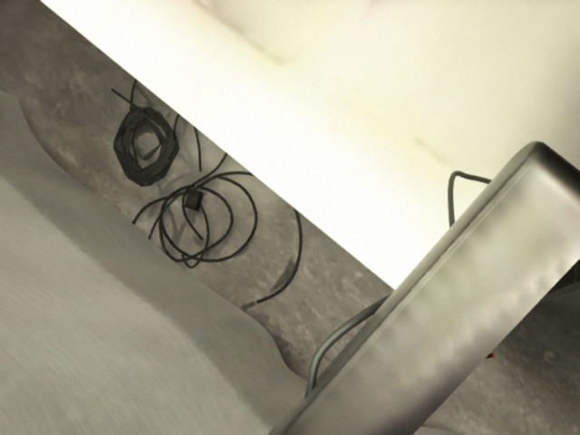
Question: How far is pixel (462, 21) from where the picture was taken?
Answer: 84.1 centimeters, roughly.

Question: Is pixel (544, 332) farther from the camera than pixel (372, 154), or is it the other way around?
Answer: It would be pixel (544, 332).

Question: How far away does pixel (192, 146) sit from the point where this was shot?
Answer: About 175.3 centimeters from the camera.

